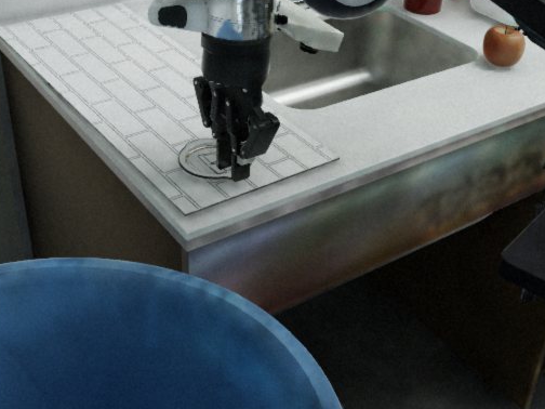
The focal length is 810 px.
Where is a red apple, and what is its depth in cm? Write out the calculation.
Location: (501, 41)
Edge pixels: (482, 46), (525, 46)
Size in pixels = 525 - 482 = 43 px
Physical size ≈ 6.4 cm
Distance from the camera = focal length * physical size / size in pixels = 810 * 6.4 / 43 = 120.6 cm
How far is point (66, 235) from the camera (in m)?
1.307
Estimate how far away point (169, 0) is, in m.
0.816
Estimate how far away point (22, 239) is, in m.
1.510
